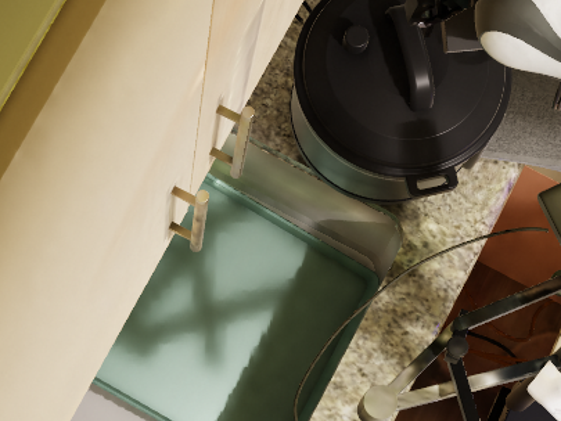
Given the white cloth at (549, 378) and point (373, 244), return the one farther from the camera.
Point (373, 244)
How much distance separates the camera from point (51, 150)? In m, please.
1.19 m
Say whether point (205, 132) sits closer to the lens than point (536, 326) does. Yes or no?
Yes
